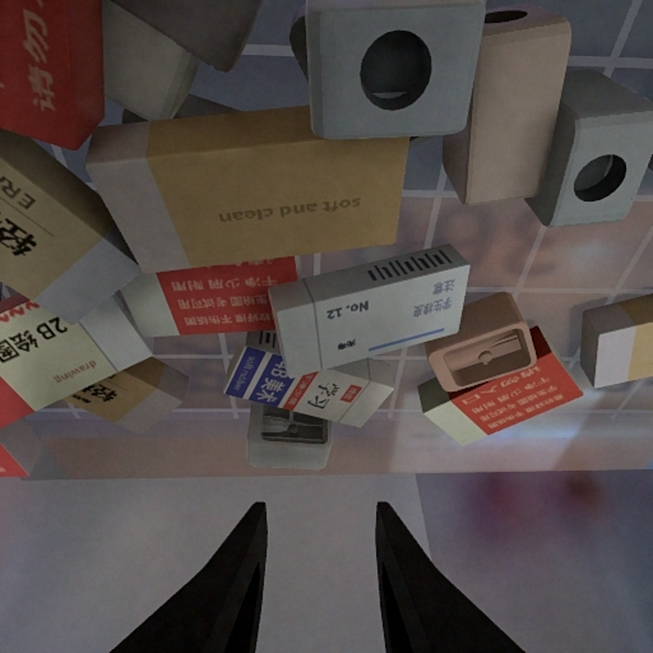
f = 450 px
### Which is nearer to the camera, would you say: the pink sharpener at pixel (501,334) or the grey sharpener at pixel (605,174)?
the grey sharpener

### need distance the grey sharpener at pixel (605,174) to the beige eraser at pixel (198,209)
In cm, please.
7.2 cm

### quick q: the beige eraser at pixel (198,209) under 12 cm from the cam?
yes

### Could you estimate how far point (537,59) is from the camera (cm)?
6.9 cm

### is point (329,106) more distant from the lens than point (214,188)
no

### From the camera, how far is point (520,374) (cm)?
13.4 cm

